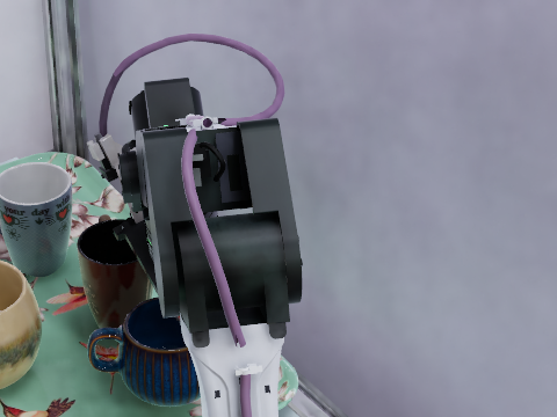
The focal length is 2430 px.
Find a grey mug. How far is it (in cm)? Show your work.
Position in the image: (24, 197)
Edges: (8, 168), (66, 258)
Apparent size = √((66 − 8)² + (258 − 168)²) = 107 px
Real size ≈ 9.7 cm
Distance = focal length × real size / apparent size = 2430 × 9.7 / 107 = 220.3 cm
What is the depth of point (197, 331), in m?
1.571
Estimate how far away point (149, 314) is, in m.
2.052
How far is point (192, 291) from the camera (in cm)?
156.2
